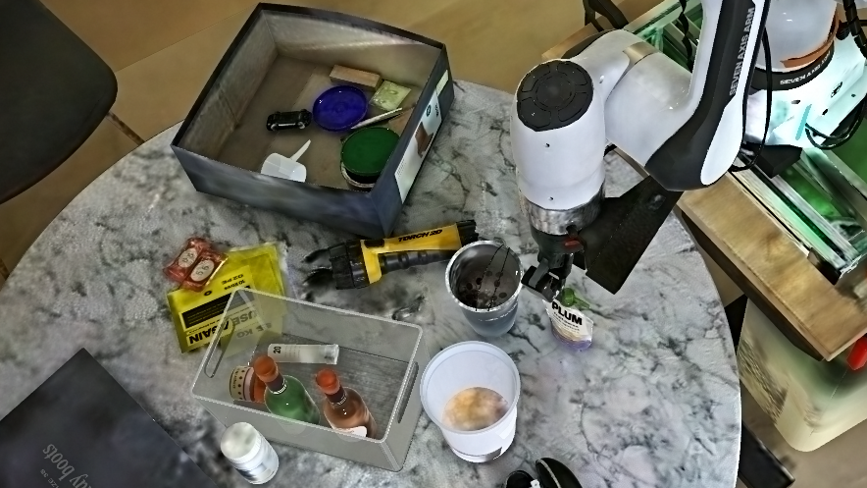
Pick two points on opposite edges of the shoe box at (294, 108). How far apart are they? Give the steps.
Real span ≈ 33.7 cm
Opposite edges: (205, 84), (432, 145)
Span in the image = √((432 - 205)² + (145 - 84)²) = 235 px
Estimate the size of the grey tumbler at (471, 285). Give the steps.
Real span ≈ 9.3 cm
Opposite edges: (445, 280), (518, 294)
Span in the image = √((518 - 445)² + (294 - 280)²) = 74 px
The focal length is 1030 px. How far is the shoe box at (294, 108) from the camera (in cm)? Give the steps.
Depth = focal length · real span / span in the image = 1030 · 33.7 / 235 = 147.7 cm
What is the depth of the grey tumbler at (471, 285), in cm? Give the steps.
Depth = focal length · real span / span in the image = 1030 · 9.3 / 74 = 129.4 cm
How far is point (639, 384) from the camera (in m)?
1.318
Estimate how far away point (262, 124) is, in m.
1.563
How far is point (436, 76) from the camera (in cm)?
145.2
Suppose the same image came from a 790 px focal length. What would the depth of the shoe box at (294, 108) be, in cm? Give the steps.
Depth = focal length · real span / span in the image = 790 · 33.7 / 235 = 113.3 cm
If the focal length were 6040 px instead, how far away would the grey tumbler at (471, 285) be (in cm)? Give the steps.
Depth = focal length · real span / span in the image = 6040 · 9.3 / 74 = 759.1 cm
